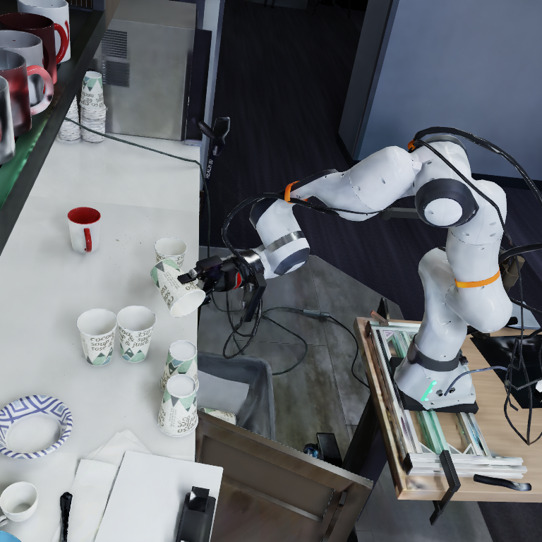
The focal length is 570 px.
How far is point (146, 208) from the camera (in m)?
1.880
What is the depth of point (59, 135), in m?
2.123
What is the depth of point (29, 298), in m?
1.459
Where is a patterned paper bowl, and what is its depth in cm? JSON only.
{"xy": [25, 423], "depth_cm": 117.3}
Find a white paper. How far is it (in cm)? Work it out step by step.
Pixel: (90, 499)
Edges: (72, 497), (105, 507)
Apparent size = √((105 − 72)² + (507 − 497)²) = 34 px
Physical size ≈ 6.4 cm
Distance from the camera = focal length × physical size ÷ apparent size = 570 × 6.4 ÷ 34 = 107.3 cm
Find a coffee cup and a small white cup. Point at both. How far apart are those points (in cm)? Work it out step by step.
Coffee cup: pixel (138, 333), depth ≈ 128.0 cm
Small white cup: pixel (15, 509), depth ≈ 102.9 cm
Difference in the image plane ≈ 33.2 cm
Depth difference = 128.0 − 102.9 = 25.1 cm
Distance = √(difference in the image plane² + depth difference²) = √(33.2² + 25.1²) = 41.6 cm
